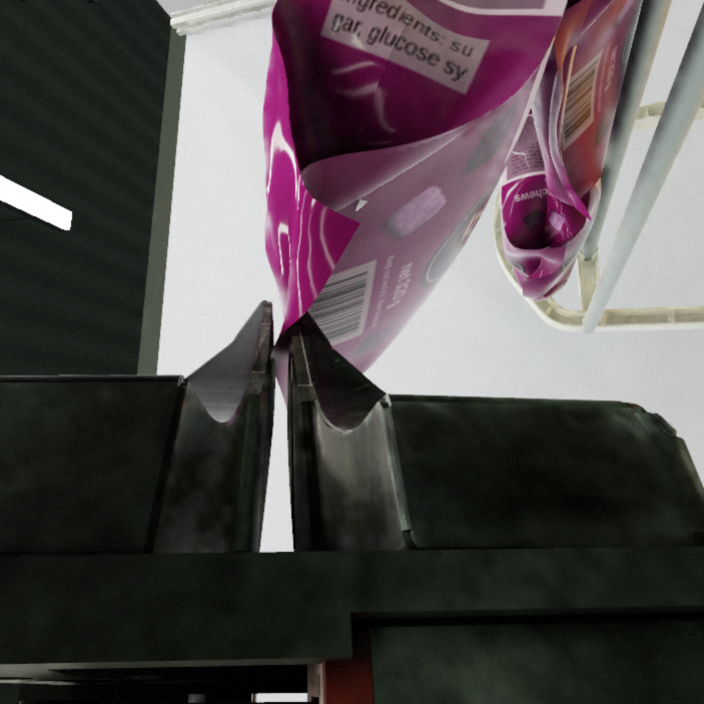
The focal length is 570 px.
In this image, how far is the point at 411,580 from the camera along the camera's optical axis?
3.2 cm

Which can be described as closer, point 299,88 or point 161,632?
point 161,632

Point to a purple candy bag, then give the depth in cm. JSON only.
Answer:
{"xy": [354, 236], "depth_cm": 11.9}

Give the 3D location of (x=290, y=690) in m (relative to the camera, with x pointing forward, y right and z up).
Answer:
(0.073, -0.008, -0.042)

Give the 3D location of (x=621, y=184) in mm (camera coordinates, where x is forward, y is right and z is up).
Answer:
(687, 314, 199)

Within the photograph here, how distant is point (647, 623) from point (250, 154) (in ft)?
2.90

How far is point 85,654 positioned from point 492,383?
690 mm

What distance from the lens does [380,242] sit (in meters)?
0.13

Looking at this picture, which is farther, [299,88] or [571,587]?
[299,88]

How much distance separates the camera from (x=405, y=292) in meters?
0.17

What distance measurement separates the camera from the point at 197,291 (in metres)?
0.83

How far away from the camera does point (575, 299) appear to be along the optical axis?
0.68m

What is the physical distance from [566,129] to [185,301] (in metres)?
0.68

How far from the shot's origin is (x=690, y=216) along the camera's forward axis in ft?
2.17

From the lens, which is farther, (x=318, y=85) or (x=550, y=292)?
(x=550, y=292)

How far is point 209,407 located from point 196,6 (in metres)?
1.01

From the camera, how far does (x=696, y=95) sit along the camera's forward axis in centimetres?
18.0

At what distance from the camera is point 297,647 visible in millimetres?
30
